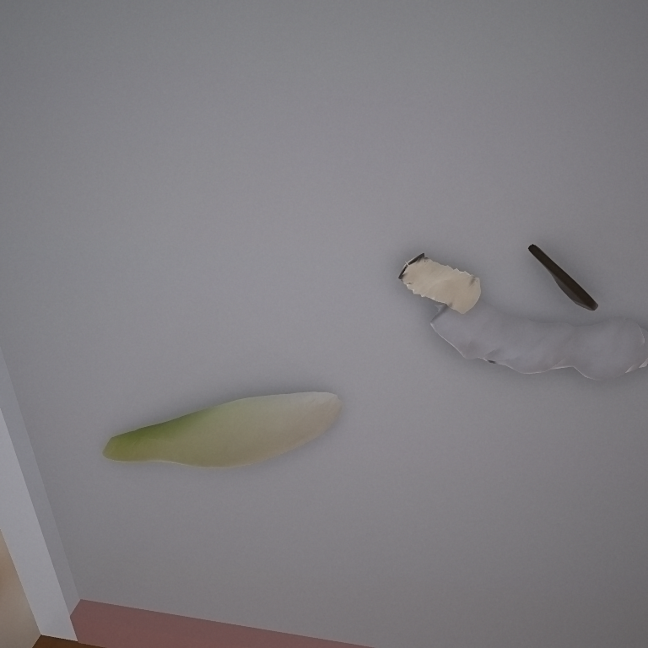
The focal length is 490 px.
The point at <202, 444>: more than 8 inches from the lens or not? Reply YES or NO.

YES.

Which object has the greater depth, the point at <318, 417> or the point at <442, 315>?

The point at <318, 417>.

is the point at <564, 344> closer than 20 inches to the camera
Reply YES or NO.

YES.

